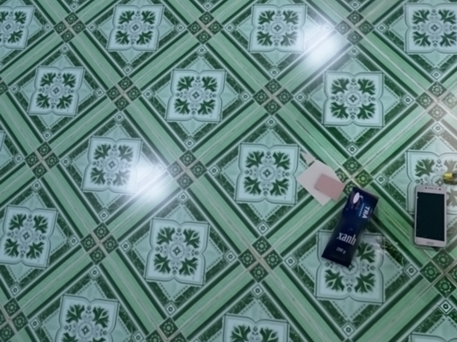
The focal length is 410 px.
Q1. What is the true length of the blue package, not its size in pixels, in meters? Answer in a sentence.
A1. It's 0.197 m long.

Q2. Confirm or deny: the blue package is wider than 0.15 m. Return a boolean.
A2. false

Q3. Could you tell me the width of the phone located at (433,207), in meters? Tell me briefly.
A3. The phone located at (433,207): about 0.075 m.

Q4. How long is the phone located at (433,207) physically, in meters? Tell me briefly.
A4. Best guess, 0.146 m.

